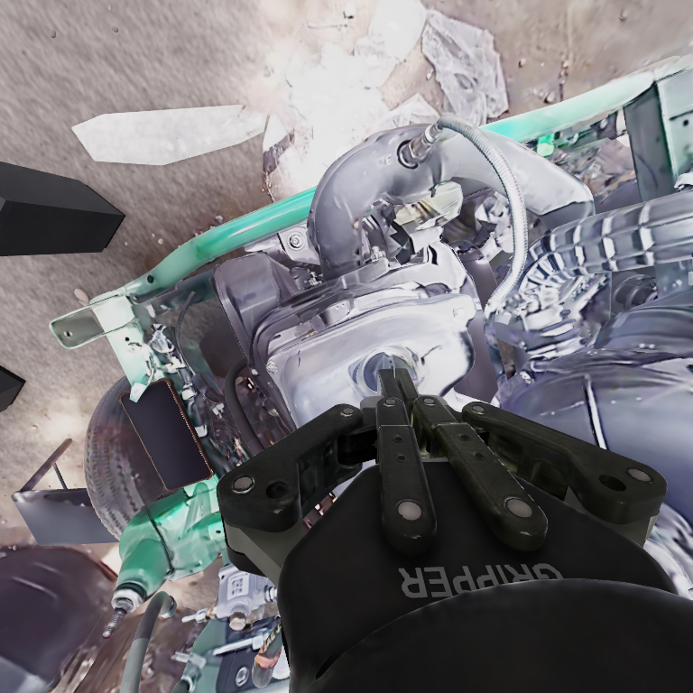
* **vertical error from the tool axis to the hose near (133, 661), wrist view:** 27.6 cm down
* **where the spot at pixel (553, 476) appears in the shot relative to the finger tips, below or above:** below
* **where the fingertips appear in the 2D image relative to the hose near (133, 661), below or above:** above
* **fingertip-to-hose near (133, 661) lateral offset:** 21.4 cm to the left
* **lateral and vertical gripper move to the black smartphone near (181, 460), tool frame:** 25.3 cm to the left / 21.3 cm down
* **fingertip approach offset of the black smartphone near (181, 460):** 19.9 cm
